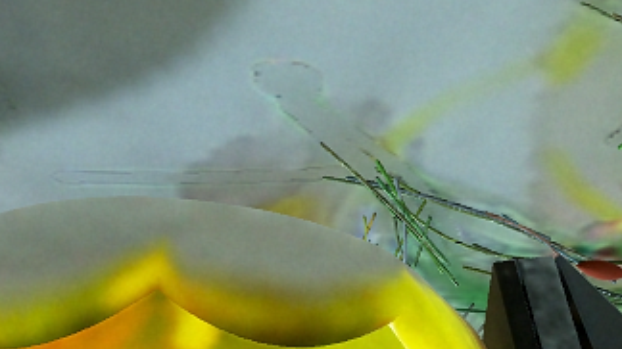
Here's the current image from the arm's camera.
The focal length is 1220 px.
Q1. What is the depth value of the spot at (471, 346)? A rough figure will do.
A1. roughly 0.09 m

Q2. Is the spot at (379, 169) nearer to the camera than the spot at (526, 348), or the other way round?
A2. the spot at (526, 348)

Q3. I'm trying to figure out if the spot at (553, 302) or the spot at (551, 248) is closer to the camera. Which?
A3. the spot at (553, 302)

Q4. How far would I have to move to get from the spot at (526, 348) to the spot at (27, 252) in a straight line? A rough figure will do.
A4. roughly 0.04 m

Q5. Say the depth of the spot at (27, 252). A rough figure will do.
A5. roughly 0.08 m

Q6. Estimate depth: the spot at (89, 269). A rough figure will do.
A6. roughly 0.08 m

